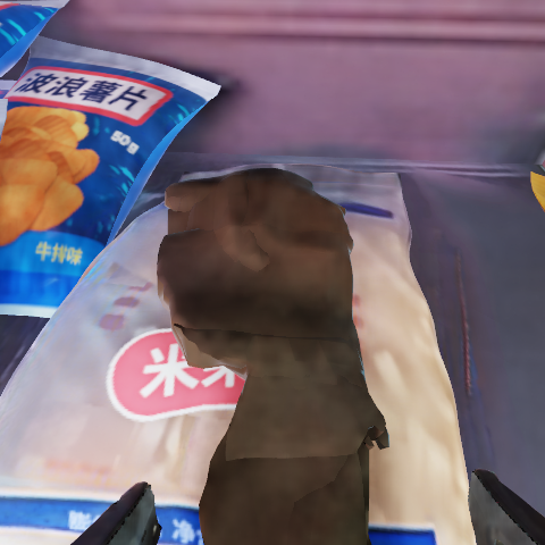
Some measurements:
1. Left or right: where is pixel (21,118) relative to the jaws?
left
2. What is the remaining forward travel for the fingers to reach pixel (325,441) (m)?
approximately 0.005 m
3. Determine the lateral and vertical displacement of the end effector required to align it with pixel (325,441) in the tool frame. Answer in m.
right 0.003 m and up 0.012 m
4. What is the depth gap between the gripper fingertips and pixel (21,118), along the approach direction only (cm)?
approximately 16.1 cm
